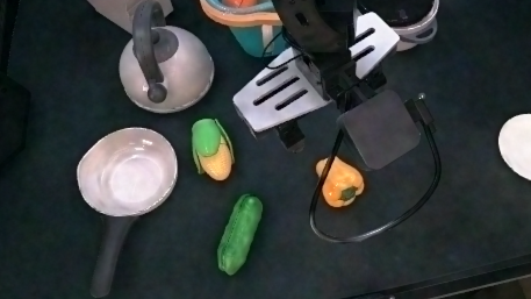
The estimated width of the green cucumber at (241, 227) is 33 millimetres.
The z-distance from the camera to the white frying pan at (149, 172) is 584 millimetres.
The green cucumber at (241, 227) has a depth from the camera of 523 millimetres.
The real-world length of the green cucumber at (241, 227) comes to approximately 91 millimetres.
